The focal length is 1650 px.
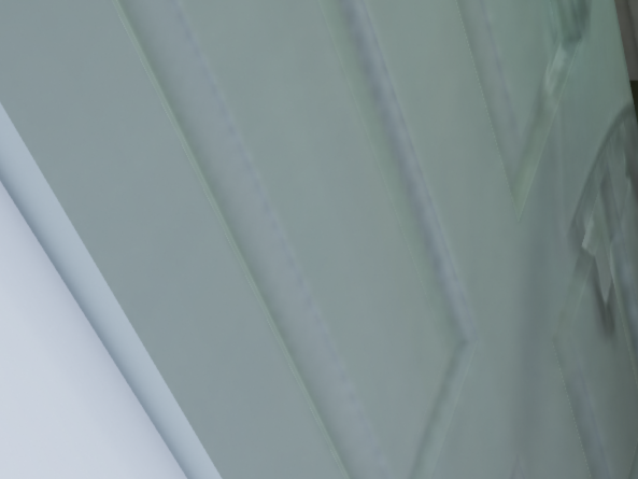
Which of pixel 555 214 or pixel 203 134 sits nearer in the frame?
pixel 203 134

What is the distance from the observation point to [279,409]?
1.019 m

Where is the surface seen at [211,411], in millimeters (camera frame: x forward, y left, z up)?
(939, 61, -98)

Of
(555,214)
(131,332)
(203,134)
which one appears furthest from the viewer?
(555,214)

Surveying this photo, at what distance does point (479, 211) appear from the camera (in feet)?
4.366

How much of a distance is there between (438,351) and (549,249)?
0.281m

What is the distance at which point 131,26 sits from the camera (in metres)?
0.850

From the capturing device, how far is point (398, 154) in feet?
3.883

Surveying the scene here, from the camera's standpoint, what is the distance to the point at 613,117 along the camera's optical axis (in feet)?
5.527

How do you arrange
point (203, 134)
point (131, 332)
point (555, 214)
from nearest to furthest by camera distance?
point (131, 332) → point (203, 134) → point (555, 214)

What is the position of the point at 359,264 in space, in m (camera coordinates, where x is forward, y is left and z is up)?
(1.120, -0.028, -0.017)

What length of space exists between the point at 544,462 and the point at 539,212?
9.75 inches

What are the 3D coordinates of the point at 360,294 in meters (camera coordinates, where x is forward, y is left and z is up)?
(1.126, -0.029, -0.037)

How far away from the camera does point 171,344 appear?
892 millimetres

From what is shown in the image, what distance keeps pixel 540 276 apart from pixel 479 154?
216 millimetres

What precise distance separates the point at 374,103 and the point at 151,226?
1.042ft

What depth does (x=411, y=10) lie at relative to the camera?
3.833 feet

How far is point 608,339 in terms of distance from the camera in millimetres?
1740

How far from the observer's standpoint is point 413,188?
3.973 ft

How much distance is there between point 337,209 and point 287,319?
0.285 feet

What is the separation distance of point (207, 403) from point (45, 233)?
170 millimetres

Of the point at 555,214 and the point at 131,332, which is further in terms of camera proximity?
the point at 555,214
